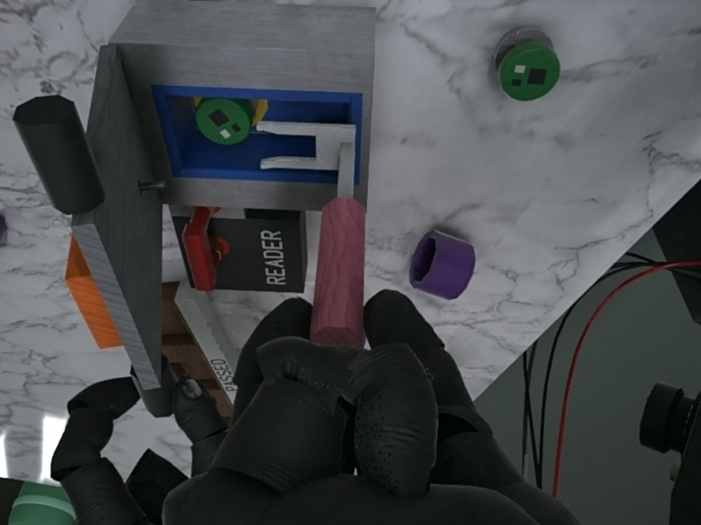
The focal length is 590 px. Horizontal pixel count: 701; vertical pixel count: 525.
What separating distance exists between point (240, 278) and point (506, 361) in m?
0.27

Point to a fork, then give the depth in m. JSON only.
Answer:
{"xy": [347, 315], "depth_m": 0.211}

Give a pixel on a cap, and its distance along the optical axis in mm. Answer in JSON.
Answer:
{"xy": [444, 270], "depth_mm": 411}

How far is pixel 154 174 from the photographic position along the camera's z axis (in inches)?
13.47

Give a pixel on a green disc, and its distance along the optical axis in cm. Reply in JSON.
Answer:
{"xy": [538, 68], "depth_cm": 31.2}

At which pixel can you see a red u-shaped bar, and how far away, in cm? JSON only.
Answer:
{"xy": [205, 277], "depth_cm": 37.9}

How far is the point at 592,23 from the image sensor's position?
32.2 cm

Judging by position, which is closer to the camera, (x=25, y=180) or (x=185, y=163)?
(x=185, y=163)

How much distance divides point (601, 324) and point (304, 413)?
172.4 centimetres

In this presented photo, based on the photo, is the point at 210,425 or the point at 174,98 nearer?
the point at 210,425

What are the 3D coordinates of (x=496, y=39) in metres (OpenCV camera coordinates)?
(0.082, -0.125, 0.331)

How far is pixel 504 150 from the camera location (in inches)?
15.16

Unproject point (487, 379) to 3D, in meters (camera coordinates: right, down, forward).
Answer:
(0.136, 0.116, 0.583)

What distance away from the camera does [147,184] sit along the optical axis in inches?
11.48

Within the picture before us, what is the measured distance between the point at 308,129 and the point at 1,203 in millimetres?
284

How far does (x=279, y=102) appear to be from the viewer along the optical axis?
1.151 feet

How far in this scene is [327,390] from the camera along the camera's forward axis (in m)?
0.14

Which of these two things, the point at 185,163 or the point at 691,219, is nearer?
the point at 185,163

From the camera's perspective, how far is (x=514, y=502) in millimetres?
139

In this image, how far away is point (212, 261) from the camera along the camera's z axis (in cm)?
38.3

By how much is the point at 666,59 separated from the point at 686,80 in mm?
21
